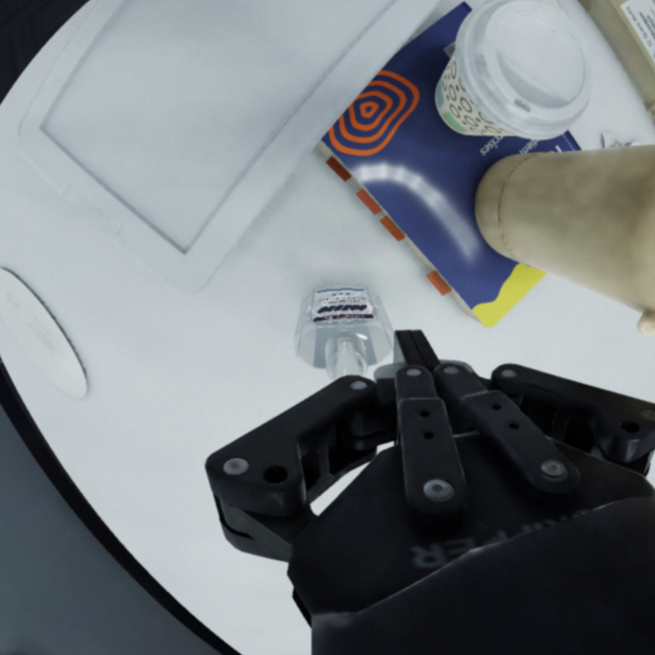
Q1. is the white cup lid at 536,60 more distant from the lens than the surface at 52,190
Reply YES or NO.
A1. NO

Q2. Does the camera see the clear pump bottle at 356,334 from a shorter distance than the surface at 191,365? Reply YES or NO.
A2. YES

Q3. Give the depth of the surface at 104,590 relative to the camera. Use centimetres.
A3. 133.6

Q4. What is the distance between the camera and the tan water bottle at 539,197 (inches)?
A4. 8.2

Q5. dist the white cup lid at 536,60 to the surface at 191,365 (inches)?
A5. 15.9

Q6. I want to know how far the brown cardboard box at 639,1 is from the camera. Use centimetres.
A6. 21.8

